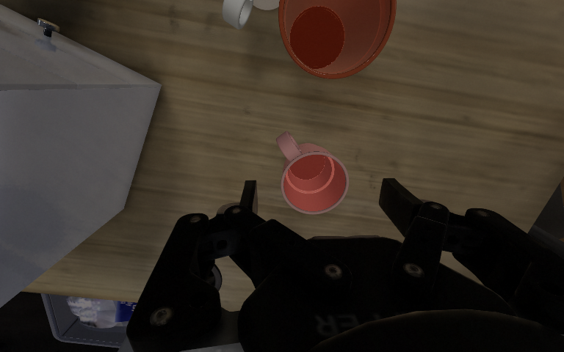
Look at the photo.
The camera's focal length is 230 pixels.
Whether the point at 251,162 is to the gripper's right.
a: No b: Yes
a
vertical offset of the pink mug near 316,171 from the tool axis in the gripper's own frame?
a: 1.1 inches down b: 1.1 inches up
a
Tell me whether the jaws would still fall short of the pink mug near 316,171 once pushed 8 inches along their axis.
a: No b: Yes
a
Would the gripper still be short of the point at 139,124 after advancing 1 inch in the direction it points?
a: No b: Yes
b
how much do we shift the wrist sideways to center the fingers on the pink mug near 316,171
0.7 inches right
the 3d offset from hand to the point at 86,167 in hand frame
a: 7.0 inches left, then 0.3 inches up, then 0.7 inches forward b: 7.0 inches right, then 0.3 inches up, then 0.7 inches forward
a
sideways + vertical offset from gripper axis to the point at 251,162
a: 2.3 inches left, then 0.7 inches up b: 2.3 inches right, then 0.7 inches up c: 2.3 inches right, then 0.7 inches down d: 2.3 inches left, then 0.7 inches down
d
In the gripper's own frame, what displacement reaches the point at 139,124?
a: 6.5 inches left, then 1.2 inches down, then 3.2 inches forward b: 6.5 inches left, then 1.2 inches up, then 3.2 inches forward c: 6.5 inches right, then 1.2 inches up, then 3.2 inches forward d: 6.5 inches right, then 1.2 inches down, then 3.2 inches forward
b
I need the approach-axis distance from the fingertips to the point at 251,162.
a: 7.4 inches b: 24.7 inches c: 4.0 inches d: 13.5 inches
c
